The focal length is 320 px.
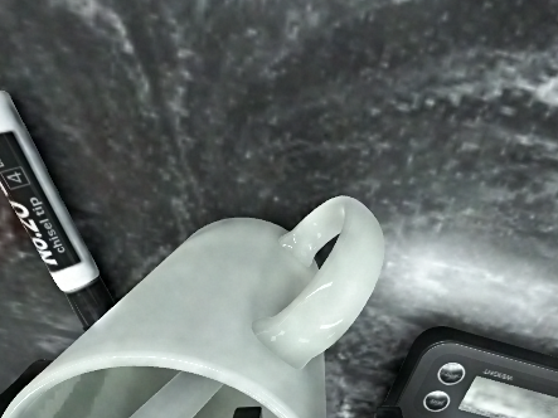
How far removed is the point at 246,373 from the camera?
0.234 ft

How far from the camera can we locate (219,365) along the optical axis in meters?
0.070

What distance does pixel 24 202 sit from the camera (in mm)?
155

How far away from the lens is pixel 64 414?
0.103m

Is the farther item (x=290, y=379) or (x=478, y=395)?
(x=478, y=395)

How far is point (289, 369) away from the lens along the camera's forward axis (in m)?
0.081

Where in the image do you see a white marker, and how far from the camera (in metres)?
(19,158), 0.153 metres

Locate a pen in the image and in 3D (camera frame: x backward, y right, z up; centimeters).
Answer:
(176, 412), at (-10.3, -3.0, -6.4)

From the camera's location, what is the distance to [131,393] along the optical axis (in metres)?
0.130

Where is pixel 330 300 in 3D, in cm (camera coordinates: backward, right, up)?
(-7.4, 1.3, -2.2)

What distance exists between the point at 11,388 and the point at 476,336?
246mm

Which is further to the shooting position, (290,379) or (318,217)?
(318,217)

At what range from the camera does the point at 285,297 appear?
10.6 centimetres

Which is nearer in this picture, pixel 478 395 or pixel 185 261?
pixel 185 261

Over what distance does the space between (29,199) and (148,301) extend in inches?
3.97

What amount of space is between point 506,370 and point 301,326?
0.149m

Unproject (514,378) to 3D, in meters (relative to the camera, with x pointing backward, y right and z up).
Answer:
(-0.152, 0.125, -0.091)

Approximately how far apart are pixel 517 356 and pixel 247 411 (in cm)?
14.8

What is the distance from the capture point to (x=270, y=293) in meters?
0.103
